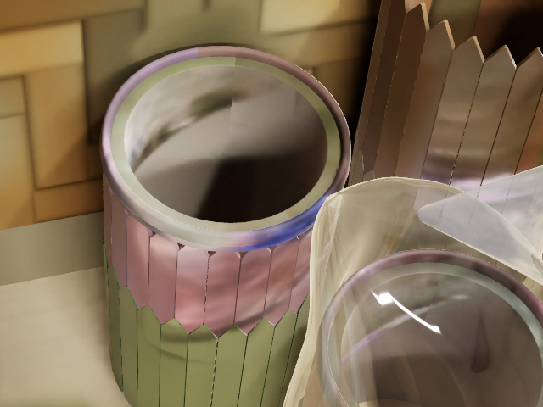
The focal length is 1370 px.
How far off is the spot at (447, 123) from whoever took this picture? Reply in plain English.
Relative to the camera, the spot at (447, 123) sits at a depth of 50.8 cm.
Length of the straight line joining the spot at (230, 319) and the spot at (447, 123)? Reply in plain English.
The estimated distance from the spot at (447, 123) to the spot at (230, 319) is 11.1 cm.
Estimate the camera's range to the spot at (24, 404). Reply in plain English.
Along the camera's viewing axis, the spot at (24, 404) is 61.3 cm out.
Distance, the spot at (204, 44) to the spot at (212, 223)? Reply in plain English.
In the real scene, the spot at (204, 44) and the spot at (212, 223) are separated by 8.8 cm, point to point.
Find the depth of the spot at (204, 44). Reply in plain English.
Along the camera's viewing axis, the spot at (204, 44) is 54.0 cm out.
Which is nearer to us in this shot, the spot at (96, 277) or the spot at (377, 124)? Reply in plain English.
Depth-wise, of the spot at (96, 277) and the spot at (377, 124), the nearer is the spot at (377, 124).
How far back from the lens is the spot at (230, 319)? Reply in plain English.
The spot at (230, 319) is at a depth of 52.4 cm.
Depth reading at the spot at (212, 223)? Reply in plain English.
Along the camera's viewing axis, the spot at (212, 223) is 48.7 cm out.
